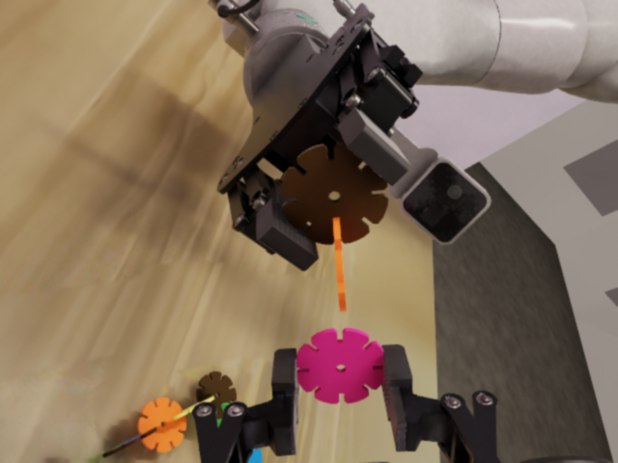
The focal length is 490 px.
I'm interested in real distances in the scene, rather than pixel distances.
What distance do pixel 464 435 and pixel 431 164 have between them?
19.8cm

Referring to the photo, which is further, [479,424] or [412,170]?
[412,170]

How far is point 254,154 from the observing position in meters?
0.191

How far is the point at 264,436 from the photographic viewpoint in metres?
0.154

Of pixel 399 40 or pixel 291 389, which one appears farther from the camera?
pixel 399 40

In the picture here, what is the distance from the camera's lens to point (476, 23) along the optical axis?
373 millimetres

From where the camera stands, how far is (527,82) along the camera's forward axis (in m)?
0.422

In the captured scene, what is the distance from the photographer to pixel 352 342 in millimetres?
169

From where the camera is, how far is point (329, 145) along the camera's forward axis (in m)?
0.199

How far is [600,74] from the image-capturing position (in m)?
0.439

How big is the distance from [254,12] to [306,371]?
0.838ft

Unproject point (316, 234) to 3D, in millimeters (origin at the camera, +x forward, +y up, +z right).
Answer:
(153, -1, 2)

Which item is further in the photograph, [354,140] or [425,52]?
[425,52]

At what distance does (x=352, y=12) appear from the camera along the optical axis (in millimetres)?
232

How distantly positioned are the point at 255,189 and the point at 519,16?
321mm

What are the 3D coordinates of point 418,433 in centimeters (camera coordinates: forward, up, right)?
(15.0, -6.2, 3.4)

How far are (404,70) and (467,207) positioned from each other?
0.506 feet
